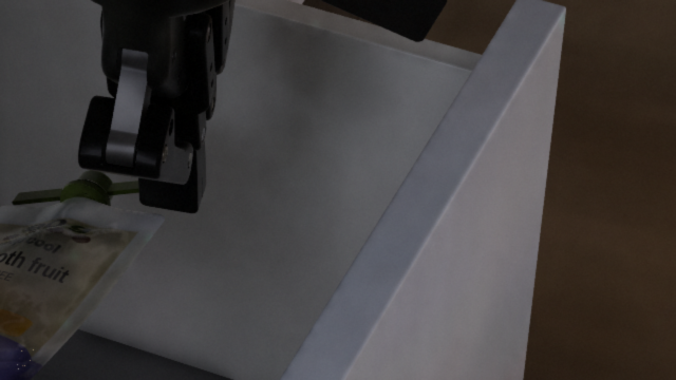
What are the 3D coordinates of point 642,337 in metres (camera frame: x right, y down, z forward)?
(0.160, 0.078, 1.359)

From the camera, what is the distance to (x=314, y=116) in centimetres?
104.4

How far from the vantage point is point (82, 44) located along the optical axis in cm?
107.1

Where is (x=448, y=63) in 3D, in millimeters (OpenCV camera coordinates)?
(43, -49, 1000)

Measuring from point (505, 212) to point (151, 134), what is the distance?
0.209 metres

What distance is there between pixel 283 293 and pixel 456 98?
19.9 centimetres

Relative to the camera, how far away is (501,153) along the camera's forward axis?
3.129 feet

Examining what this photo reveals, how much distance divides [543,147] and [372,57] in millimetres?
77

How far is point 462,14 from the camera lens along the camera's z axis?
5.145 feet

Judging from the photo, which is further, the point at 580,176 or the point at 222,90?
the point at 580,176

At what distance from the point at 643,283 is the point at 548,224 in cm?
6.7

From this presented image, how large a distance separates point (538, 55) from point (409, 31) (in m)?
0.212

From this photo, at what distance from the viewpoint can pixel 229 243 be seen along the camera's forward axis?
3.635ft

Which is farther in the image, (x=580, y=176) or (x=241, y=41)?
(x=580, y=176)

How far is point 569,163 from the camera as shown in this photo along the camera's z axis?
57.68 inches

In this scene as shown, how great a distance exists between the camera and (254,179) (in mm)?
1079

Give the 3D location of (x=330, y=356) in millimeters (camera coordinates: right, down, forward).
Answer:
(-3, 54, 839)

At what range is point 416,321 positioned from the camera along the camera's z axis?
903 mm

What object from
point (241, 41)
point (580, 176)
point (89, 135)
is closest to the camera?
point (89, 135)

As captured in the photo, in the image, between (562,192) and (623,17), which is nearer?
(562,192)

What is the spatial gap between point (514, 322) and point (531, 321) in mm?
300

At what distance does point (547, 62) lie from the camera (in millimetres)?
985

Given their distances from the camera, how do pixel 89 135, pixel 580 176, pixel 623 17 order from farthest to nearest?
pixel 623 17
pixel 580 176
pixel 89 135
